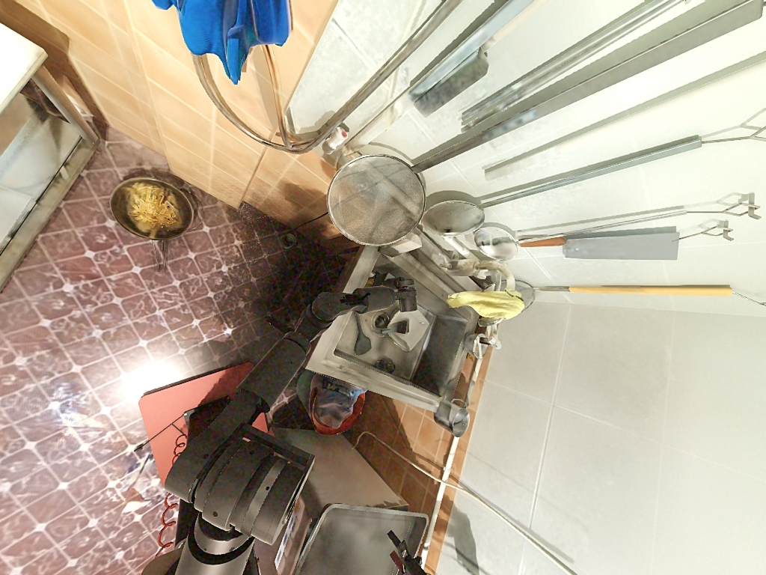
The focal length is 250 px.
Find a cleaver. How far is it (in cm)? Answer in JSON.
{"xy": [664, 250], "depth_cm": 58.8}
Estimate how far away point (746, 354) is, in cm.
72.2
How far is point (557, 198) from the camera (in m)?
0.588
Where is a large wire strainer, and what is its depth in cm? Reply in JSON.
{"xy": [390, 188], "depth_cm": 70.0}
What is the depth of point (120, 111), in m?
0.920
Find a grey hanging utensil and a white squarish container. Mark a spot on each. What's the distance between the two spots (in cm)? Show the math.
Grey hanging utensil: at (468, 68), depth ≈ 35.4 cm
White squarish container: at (416, 329), depth ≈ 132.7 cm
Offset across the image ≈ 54.5 cm
Depth offset = 132.7 − 35.4 = 97.3 cm
Straight-line distance = √(offset across the image² + depth offset²) = √(54.5² + 97.3²) = 111.5 cm
